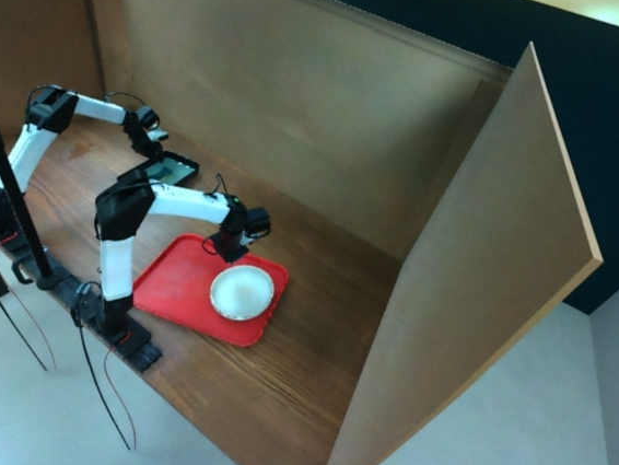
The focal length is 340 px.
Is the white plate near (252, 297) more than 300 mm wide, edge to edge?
No.
